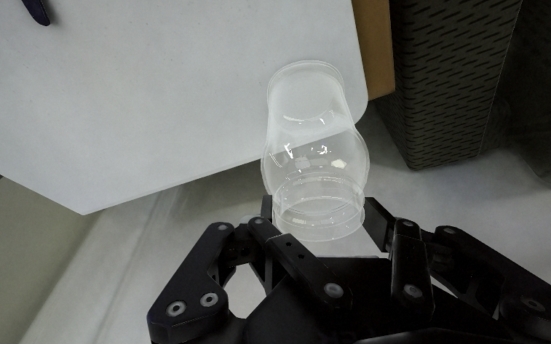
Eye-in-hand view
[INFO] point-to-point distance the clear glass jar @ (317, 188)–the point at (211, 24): 194 mm
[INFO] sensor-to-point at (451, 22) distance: 254 mm
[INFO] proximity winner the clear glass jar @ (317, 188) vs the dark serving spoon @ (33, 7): the clear glass jar
